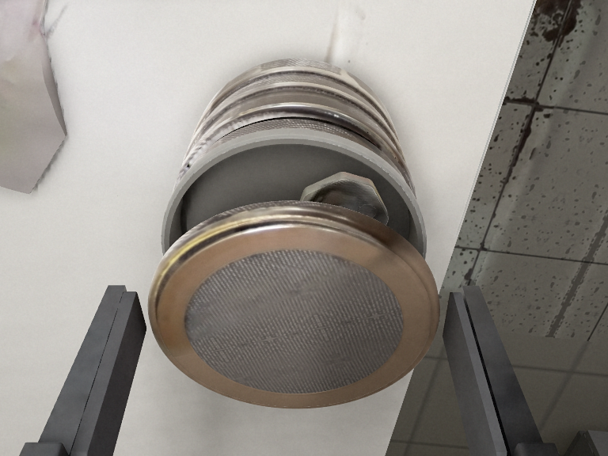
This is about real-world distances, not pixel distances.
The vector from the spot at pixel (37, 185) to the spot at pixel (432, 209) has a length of 13.9 cm.
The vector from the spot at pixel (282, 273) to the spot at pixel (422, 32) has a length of 9.1 cm.
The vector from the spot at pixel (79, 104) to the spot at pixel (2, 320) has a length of 10.6 cm.
